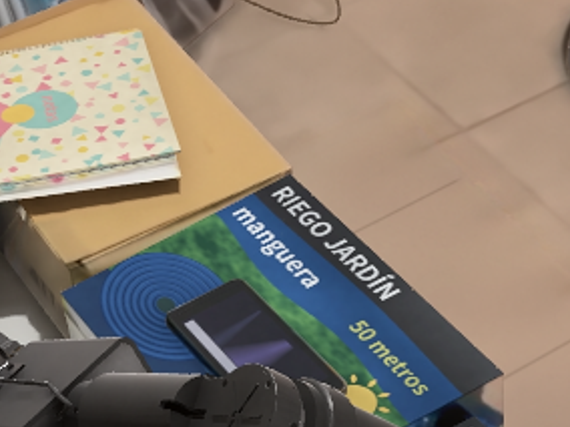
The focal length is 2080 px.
[request] How far is the point at (21, 301) from me, looking through this camera? Answer in a sentence.
[reply] Along the camera's viewing axis, the point at (21, 301) is 6.8 ft out.
[request] Need depth of the point at (340, 289) from the camera. Answer in a sentence.
[reply] Relative to the camera, the point at (340, 289) sits at a depth of 6.2 ft.
[request] How far is the patterned notebook at (115, 99) from me, looking through this camera? Answer in a sentence.
[reply] Measured from the camera, the patterned notebook at (115, 99) is 6.7 ft away.
[request] What's the camera's distance to the point at (167, 283)? Answer in a sentence.
[reply] From where the picture was taken, the point at (167, 283) is about 6.3 ft away.
[request] Tell me the distance from the viewpoint to the point at (11, 285). Answer in a sentence.
[reply] From the lens, the point at (11, 285) is about 6.9 ft away.
[request] how far away is the point at (434, 339) from the camera in this shot
Answer in a sentence.
[reply] In camera coordinates, the point at (434, 339) has a depth of 6.1 ft.
[request] Roughly how far is the point at (11, 285) from the patterned notebook at (115, 99) in the actual scene? Reply in plain English.
[reply] Straight-line distance, the point at (11, 285) to the patterned notebook at (115, 99): 0.7 ft.
